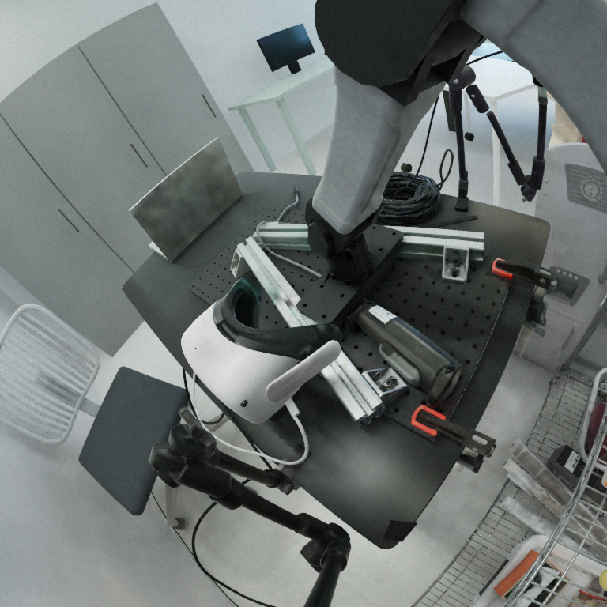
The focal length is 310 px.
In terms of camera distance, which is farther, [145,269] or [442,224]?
[145,269]

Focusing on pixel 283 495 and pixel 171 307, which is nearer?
pixel 171 307

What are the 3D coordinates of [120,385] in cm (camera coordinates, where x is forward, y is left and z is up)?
(104.1, 72.0, -32.2)

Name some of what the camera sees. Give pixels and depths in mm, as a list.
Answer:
- laptop [195,209]: 808 mm
- office chair [133,436]: 864 mm
- dark grey cylinder [426,366]: 342 mm
- long clear packaging [522,458]: 659 mm

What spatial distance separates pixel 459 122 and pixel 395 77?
1.390 ft

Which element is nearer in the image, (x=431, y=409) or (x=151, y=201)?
(x=431, y=409)

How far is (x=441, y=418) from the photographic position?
32.5 cm

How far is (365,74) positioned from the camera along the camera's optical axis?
0.414 feet

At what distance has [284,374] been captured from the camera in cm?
29.8

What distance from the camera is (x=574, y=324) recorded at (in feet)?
2.231

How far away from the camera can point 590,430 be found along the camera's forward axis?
536 mm

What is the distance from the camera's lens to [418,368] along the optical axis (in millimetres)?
347

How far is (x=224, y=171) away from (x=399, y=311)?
25.59 inches

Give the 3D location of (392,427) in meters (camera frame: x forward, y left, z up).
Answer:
(0.362, -0.114, -0.159)

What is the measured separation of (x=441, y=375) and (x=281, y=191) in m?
0.689

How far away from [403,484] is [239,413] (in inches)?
8.37

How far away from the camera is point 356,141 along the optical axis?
0.207 meters

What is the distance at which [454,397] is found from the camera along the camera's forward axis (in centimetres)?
34.1
